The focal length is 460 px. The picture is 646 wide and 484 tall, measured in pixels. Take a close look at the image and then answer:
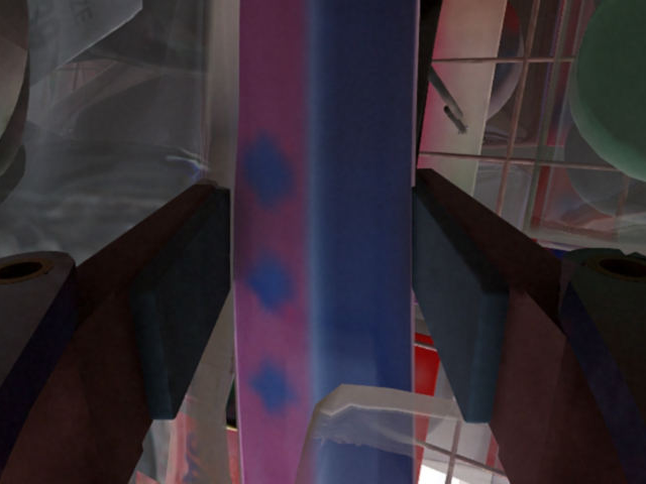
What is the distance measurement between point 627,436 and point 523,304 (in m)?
0.023

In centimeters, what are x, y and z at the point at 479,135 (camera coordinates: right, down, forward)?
(9.3, -6.3, 28.0)

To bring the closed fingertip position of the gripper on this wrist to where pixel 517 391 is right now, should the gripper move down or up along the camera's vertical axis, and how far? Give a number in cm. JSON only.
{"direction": "down", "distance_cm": 2.3}

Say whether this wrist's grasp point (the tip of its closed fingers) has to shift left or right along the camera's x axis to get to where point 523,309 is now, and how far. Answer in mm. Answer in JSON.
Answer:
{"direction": "right", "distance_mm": 21}

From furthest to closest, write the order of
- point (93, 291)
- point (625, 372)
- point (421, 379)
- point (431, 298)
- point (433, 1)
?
point (421, 379)
point (433, 1)
point (431, 298)
point (93, 291)
point (625, 372)

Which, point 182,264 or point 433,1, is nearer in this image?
point 182,264

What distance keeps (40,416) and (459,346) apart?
48 millimetres

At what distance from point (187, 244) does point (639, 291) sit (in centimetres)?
5.2

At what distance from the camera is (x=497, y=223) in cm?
7.0

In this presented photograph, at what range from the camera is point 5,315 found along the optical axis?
3.5 cm

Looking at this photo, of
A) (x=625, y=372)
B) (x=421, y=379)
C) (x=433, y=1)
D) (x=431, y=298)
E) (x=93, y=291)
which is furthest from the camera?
(x=421, y=379)

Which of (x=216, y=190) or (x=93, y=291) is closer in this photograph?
(x=93, y=291)

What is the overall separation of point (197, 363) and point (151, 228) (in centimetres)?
2.2

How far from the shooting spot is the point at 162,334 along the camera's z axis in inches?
2.16

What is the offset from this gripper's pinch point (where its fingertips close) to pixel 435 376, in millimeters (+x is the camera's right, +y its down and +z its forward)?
(67, 86, 167)

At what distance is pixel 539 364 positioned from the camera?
0.148ft

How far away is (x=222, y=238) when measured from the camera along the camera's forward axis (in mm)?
88

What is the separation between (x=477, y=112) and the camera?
281mm

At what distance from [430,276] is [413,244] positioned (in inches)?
0.63

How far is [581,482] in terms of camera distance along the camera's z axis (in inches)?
1.75

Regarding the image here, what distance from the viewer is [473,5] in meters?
0.284

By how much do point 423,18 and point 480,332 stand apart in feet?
0.409

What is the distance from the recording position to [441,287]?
0.232ft

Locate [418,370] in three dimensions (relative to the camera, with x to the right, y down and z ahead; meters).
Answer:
(0.057, 0.078, 0.283)

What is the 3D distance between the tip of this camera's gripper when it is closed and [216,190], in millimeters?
27

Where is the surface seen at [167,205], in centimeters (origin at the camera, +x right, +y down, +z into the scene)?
(-2.8, -0.6, 8.1)

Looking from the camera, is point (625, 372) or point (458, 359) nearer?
point (625, 372)
